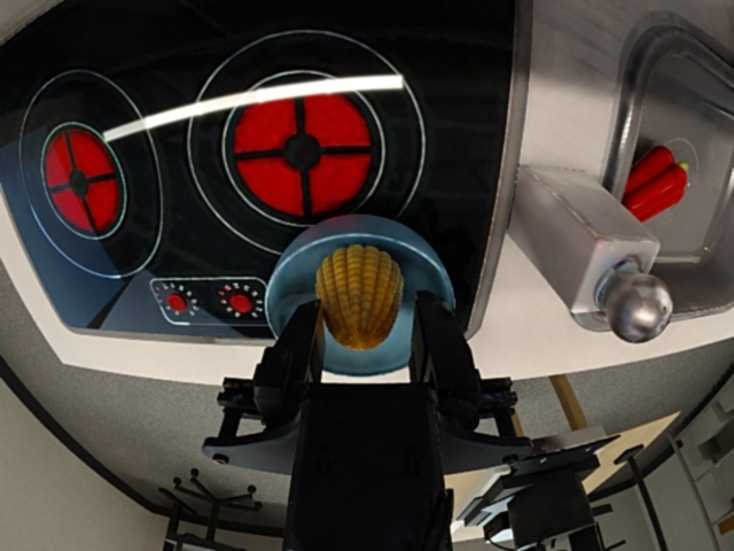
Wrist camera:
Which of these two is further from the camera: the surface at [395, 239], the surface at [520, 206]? surface at [520, 206]
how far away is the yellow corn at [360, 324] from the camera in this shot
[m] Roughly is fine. 0.12
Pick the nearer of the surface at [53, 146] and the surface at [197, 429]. surface at [53, 146]
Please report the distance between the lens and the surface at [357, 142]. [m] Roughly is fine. 0.13
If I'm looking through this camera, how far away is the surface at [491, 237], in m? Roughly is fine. 0.15
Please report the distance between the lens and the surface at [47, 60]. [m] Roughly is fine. 0.09
